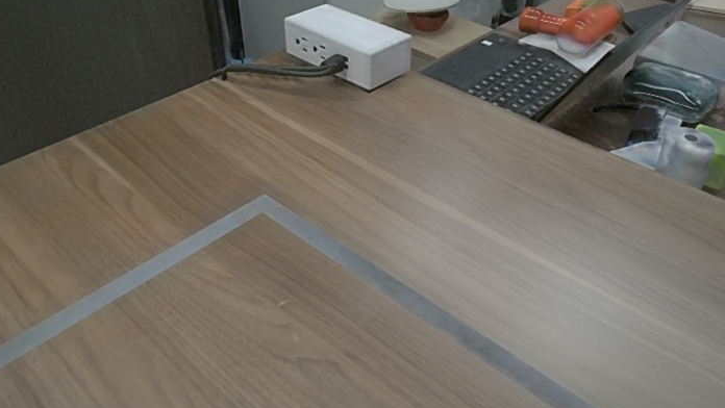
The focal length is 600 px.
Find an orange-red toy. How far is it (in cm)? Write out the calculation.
Position in the image: (594, 15)
Edges: (532, 34), (621, 21)
Span in the image = √((621 − 532)² + (34 − 21)²) = 90 px
Physical span ≈ 14.7 cm
Distance from the camera = focal length × physical span ÷ span in the image = 600 × 14.7 ÷ 90 = 98.0 cm
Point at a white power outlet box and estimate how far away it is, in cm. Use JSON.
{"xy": [368, 50], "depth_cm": 63.3}
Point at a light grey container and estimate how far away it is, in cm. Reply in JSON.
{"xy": [700, 47], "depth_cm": 87.0}
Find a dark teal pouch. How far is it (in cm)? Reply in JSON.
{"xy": [659, 90], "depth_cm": 82.8}
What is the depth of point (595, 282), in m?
0.442
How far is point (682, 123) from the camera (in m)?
0.831
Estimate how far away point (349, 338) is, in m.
0.402
